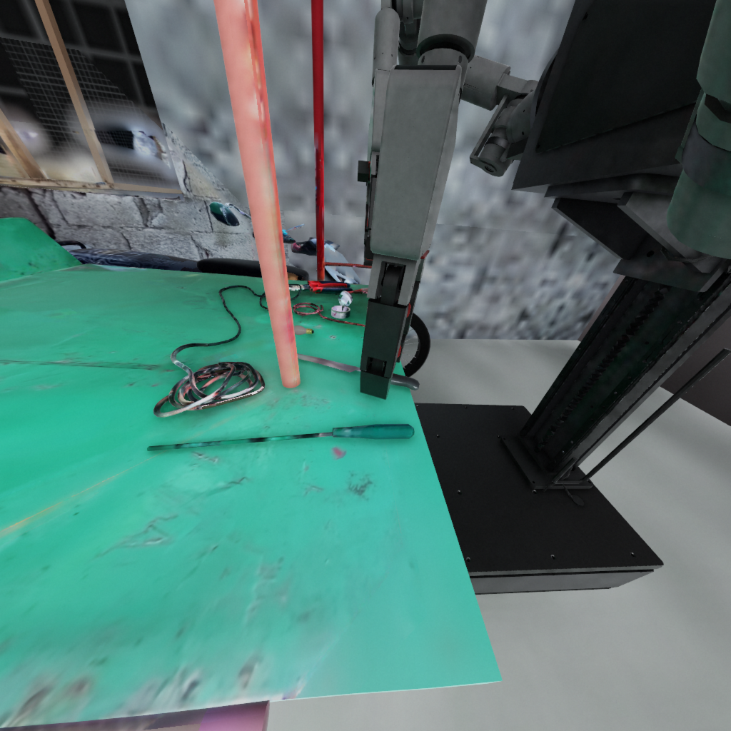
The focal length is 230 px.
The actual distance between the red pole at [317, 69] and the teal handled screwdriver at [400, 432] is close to 34.8 inches.
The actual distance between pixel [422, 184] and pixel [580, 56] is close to 16.6 inches.
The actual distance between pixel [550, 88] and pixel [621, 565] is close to 37.2 inches.
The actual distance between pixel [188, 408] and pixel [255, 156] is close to 10.8 inches.
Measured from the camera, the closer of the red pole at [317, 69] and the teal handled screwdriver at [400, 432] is the teal handled screwdriver.
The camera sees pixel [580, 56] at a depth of 12.5 inches.
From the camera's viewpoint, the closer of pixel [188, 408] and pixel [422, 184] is pixel [422, 184].
